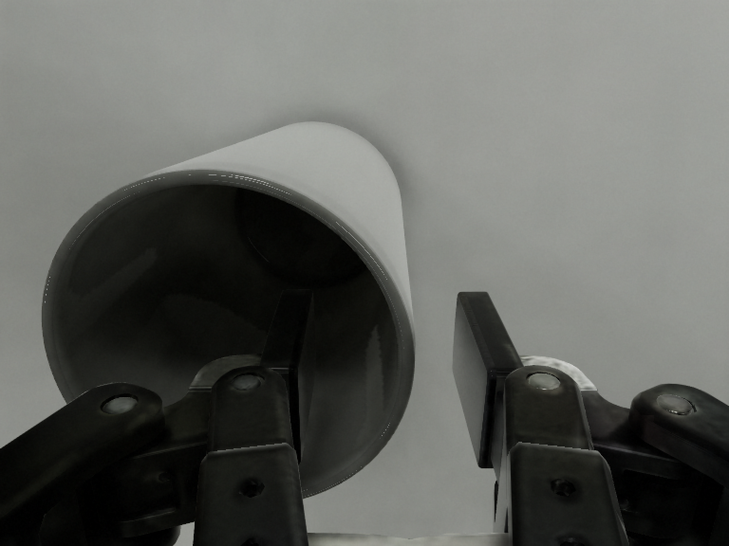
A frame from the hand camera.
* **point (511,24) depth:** 23 cm.
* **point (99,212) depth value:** 13 cm.
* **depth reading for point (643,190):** 24 cm.
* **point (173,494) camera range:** 10 cm.
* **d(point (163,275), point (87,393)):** 10 cm.
